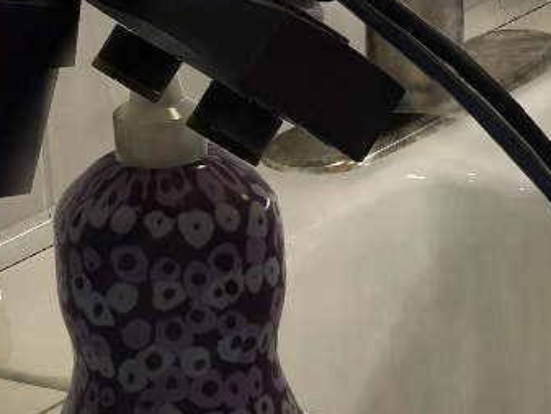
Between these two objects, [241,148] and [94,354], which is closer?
[241,148]

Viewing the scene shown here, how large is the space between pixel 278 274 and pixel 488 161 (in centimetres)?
72.9

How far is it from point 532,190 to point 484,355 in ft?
0.304

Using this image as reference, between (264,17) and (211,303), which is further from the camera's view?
(211,303)

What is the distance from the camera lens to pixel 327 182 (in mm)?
1509

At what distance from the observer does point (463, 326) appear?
5.157 feet

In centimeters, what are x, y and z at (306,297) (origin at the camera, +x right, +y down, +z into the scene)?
(1.5, 4.4, 146.2)

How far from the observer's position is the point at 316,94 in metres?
0.666

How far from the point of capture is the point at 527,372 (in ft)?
5.182

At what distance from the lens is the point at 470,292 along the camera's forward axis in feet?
5.146

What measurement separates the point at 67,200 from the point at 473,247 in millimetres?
736

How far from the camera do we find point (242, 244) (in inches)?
33.01

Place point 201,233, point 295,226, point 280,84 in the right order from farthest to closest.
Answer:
1. point 295,226
2. point 201,233
3. point 280,84

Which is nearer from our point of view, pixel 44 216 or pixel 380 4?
pixel 380 4

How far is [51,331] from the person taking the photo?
1.325 m

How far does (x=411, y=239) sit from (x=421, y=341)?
0.056 meters

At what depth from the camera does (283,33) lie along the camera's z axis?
658 mm

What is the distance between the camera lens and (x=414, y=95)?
158.4cm

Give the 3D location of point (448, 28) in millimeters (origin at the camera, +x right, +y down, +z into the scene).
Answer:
(92, -94, 1579)

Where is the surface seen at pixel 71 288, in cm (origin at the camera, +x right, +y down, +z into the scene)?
(-5.8, 2.3, 84.3)

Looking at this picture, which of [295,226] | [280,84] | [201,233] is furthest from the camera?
[295,226]

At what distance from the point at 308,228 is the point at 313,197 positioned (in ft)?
0.103

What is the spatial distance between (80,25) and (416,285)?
0.229 m
